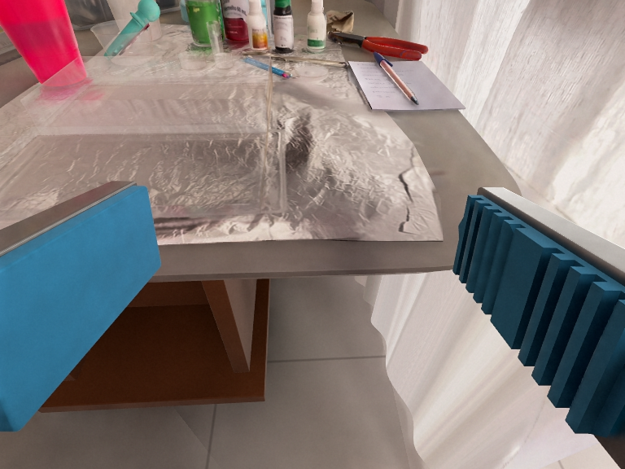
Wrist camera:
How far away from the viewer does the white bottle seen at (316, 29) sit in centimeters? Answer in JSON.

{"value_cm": 44.0}

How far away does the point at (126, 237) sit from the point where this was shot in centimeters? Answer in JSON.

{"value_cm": 7.0}

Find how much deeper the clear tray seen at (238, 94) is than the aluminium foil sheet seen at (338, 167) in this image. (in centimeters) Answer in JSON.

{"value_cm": 8.8}

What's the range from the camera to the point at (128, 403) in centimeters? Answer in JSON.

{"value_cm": 82.0}

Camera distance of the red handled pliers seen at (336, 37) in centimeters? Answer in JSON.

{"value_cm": 47.2}

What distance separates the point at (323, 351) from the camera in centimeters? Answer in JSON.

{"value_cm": 95.7}

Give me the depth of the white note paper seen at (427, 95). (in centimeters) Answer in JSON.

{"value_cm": 35.4}

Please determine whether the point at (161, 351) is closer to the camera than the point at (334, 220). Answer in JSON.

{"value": false}

